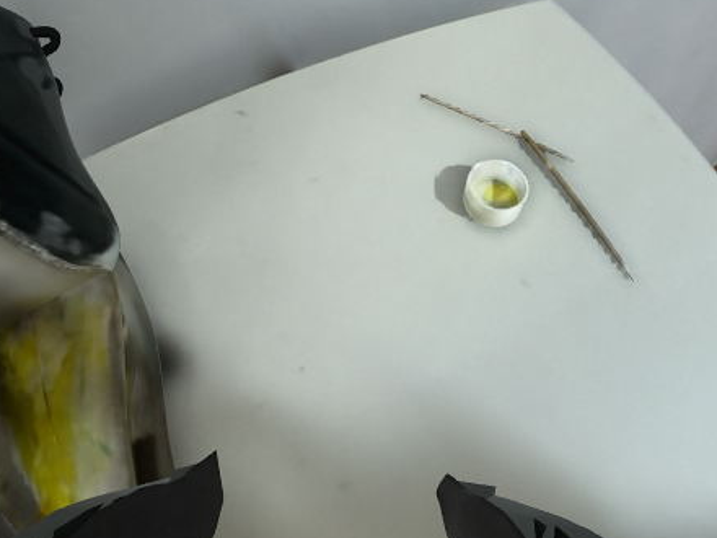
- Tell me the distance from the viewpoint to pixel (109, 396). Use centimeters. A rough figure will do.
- 19cm, roughly.
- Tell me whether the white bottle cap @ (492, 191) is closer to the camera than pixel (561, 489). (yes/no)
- no
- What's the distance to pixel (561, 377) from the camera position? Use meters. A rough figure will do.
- It's roughly 0.21m from the lens.
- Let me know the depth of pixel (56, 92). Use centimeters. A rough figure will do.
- It's roughly 18cm from the lens.
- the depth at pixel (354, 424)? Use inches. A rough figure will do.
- 8in, roughly.
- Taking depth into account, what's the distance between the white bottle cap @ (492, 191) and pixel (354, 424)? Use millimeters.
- My estimate is 136mm.
